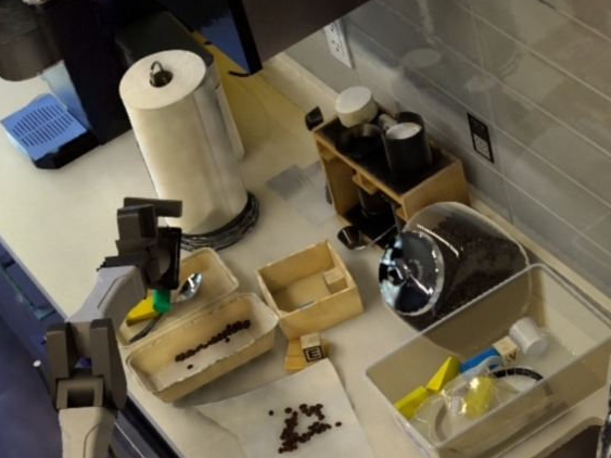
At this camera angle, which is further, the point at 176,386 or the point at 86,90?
the point at 86,90

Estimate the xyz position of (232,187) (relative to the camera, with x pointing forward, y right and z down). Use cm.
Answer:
(272.0, -12.3, -7.1)

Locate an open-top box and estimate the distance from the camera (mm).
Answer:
(282, 284), 2649 mm

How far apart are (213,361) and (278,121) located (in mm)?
616

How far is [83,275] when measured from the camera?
2.798 meters

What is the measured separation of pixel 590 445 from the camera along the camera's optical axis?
2.350 metres

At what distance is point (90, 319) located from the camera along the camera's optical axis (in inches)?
87.20

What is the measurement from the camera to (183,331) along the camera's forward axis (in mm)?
2590

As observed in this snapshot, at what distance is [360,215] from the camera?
2.723 m

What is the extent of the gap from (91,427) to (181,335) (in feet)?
1.463

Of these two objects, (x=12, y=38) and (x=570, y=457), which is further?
(x=12, y=38)

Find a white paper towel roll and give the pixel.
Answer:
(181, 113)

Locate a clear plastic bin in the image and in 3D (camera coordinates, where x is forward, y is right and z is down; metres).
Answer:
(414,365), at (2.363, 0.160, 0.200)

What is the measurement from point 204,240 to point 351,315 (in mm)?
357

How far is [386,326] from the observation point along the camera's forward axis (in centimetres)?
254.0

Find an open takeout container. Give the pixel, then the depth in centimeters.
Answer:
(221, 302), 260.9 centimeters

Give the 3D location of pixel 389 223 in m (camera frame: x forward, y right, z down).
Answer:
(2.693, 0.140, -0.010)

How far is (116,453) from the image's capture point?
9.410 ft

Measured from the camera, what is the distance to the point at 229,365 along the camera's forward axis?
249.5 centimetres

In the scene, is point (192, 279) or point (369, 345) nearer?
point (369, 345)

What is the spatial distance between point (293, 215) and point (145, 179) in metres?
0.327
